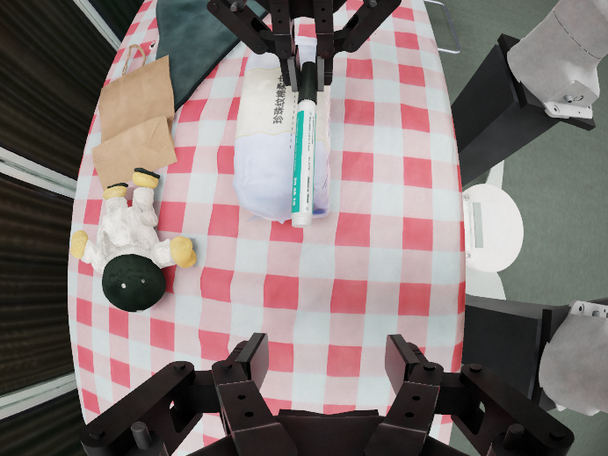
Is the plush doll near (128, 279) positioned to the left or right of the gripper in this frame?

That's left.

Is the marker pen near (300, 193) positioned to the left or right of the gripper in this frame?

That's left.

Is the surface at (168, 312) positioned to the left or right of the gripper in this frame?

That's left.

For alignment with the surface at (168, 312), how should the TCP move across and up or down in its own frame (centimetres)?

It's 21.1 centimetres to the left and 4.9 centimetres down in the gripper's frame.

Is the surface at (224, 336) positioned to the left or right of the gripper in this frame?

That's left.

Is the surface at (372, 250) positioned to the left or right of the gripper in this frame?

That's right.

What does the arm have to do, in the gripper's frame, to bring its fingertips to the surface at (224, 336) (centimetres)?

Measured from the fingertips in the gripper's own frame, the surface at (224, 336) lies 12.8 centimetres to the left, 7.2 centimetres down and 18.1 centimetres forward.

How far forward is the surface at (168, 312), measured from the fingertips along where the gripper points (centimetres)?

Approx. 18.6 centimetres.

